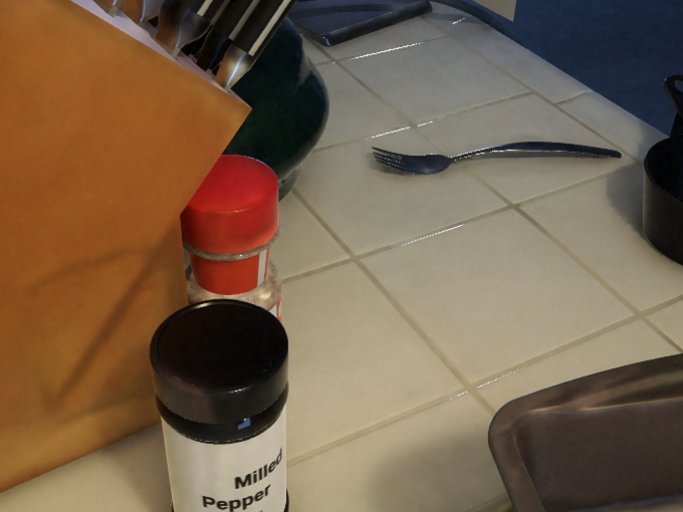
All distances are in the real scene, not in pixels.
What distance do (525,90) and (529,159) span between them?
0.10 meters

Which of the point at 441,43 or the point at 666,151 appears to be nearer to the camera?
the point at 666,151

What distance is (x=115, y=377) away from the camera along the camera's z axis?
36.7 centimetres

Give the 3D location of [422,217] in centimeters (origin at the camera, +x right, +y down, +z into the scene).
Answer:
(4.9, -2.3, 53.1)

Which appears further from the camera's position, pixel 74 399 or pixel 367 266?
pixel 367 266

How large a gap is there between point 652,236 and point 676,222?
1.11 inches

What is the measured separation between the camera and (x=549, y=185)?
563 millimetres

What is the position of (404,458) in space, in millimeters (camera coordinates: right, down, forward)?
(28, 89, 388)

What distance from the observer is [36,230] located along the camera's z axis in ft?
1.01

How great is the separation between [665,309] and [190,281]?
25.5 centimetres

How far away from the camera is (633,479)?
29.8 centimetres

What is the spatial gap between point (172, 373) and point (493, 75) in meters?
0.47

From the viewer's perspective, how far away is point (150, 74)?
0.30 metres

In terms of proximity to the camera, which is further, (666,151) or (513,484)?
(666,151)

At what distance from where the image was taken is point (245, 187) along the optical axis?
0.35 metres

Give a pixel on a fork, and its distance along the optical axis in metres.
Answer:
(412, 168), 0.568 metres

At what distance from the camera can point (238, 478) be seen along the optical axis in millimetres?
301

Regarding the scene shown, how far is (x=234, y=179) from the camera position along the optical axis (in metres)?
0.36
